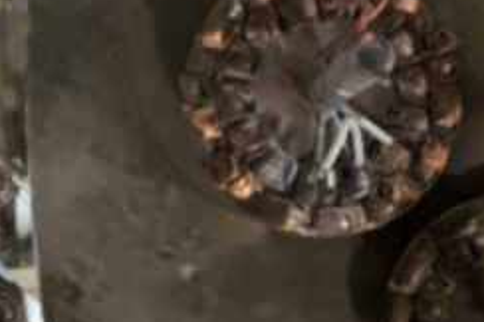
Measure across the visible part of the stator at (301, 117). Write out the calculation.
Actual size: about 13.7 cm
Edge pixels: (224, 195), (419, 0)
Apparent size = sqrt((419 - 224)^2 + (195 - 0)^2) = 276 px
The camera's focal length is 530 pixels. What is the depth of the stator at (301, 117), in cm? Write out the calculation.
Distance from the camera = focal length * actual size / apparent size = 530 * 13.7 / 276 = 26.3 cm
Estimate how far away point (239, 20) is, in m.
0.260
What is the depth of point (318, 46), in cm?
26.5
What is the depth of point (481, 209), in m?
0.271
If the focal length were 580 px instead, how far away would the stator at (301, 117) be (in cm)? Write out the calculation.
Distance from the camera = focal length * actual size / apparent size = 580 * 13.7 / 276 = 28.8 cm
